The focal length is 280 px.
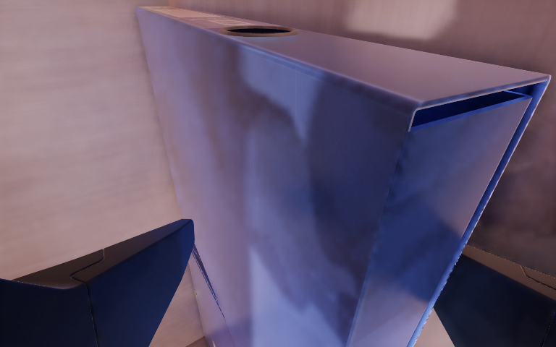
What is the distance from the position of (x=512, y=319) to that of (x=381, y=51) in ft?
0.223

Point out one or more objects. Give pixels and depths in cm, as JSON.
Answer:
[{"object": "blue folder", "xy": [310, 184], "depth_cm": 6.2}]

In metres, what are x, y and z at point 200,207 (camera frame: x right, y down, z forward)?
(-0.059, 0.026, 0.215)

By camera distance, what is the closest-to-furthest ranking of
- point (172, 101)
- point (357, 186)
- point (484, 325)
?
1. point (357, 186)
2. point (484, 325)
3. point (172, 101)

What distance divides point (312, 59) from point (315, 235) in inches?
1.53

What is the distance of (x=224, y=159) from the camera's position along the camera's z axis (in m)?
0.121

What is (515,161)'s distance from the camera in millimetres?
81

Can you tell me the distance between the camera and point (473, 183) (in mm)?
58

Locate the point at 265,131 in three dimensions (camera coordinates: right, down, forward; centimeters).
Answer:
(-0.3, -1.1, 7.6)

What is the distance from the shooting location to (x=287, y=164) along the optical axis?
70 millimetres

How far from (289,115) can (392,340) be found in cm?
7.4

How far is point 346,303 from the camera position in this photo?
6.1cm

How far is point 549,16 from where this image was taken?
0.067 meters

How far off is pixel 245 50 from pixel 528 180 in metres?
0.087

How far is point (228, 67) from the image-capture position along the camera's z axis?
0.089m

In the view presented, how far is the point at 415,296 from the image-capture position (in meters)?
0.075

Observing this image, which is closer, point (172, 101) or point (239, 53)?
point (239, 53)

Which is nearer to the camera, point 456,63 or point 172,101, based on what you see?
point 456,63
